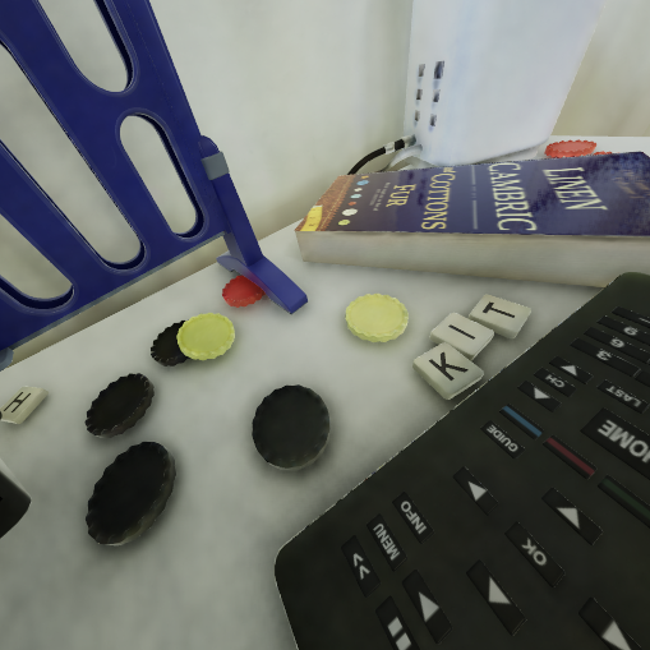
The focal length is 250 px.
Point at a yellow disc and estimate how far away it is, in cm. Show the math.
Pixel: (197, 340)
Endpoints: (177, 336), (234, 336)
Apparent size = 234 − 177 = 57 px
Real size ≈ 3.2 cm
Depth = focal length × real size ÷ apparent size = 250 × 3.2 ÷ 57 = 14.0 cm
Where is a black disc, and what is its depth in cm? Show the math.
Pixel: (294, 438)
Endpoints: (253, 427), (330, 427)
Apparent size = 330 − 253 = 77 px
Real size ≈ 3.2 cm
Depth = focal length × real size ÷ apparent size = 250 × 3.2 ÷ 77 = 10.4 cm
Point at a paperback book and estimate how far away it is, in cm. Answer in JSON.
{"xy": [577, 203], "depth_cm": 12.6}
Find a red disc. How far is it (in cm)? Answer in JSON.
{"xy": [249, 291], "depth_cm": 17.2}
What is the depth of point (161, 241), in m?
0.127
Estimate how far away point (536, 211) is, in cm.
12.9
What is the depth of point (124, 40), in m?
0.091
